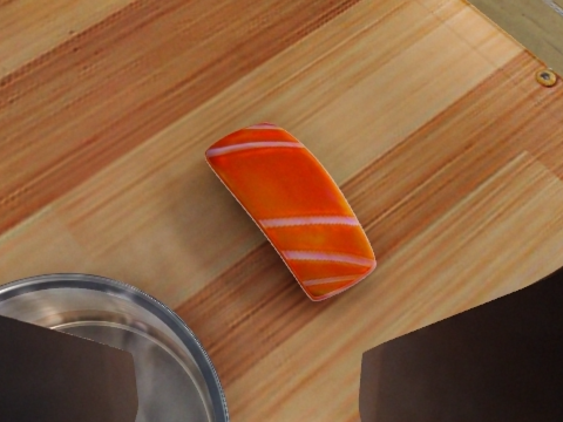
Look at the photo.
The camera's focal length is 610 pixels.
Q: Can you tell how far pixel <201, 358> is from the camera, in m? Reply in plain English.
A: In this image, the depth of pixel <201, 358> is roughly 0.163 metres.
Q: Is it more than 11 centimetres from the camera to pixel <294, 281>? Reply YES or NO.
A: YES
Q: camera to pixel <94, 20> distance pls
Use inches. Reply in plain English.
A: The camera is separated from pixel <94, 20> by 9.9 inches.
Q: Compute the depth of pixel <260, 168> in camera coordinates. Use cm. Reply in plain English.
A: Pixel <260, 168> lies at roughly 19.3 centimetres from the camera.
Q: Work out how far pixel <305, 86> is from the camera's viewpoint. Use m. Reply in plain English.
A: Pixel <305, 86> has a depth from the camera of 0.236 metres.
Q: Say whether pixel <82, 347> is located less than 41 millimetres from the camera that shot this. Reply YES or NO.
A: NO
